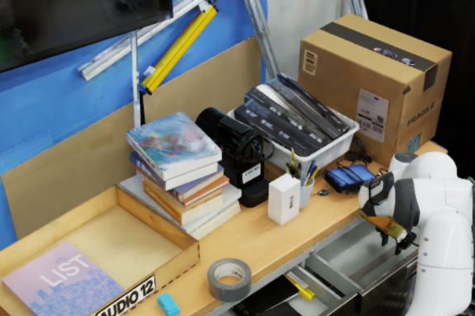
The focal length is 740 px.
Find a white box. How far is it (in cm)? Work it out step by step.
Pixel: (289, 208)
Endpoints: (283, 223), (285, 174)
Span in pixels = sqrt((285 - 283)**2 + (223 - 174)**2) = 49 px
Physical span ~ 14.3 cm
Distance from the camera = focal length * physical span / span in pixels = 740 * 14.3 / 49 = 216.0 cm
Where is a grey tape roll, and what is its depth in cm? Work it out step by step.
Pixel: (215, 268)
Endpoints: (207, 280), (251, 280)
Span in pixels = 251 - 207 = 44 px
Physical span ~ 11.2 cm
Distance from the camera = focal length * physical span / span in pixels = 740 * 11.2 / 44 = 188.4 cm
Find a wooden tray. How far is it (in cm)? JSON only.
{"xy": [131, 245], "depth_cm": 205.0}
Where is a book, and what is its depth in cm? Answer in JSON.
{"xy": [211, 225], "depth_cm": 208.9}
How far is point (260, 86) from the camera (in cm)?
229.7
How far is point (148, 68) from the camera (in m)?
2.391
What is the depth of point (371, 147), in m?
2.317
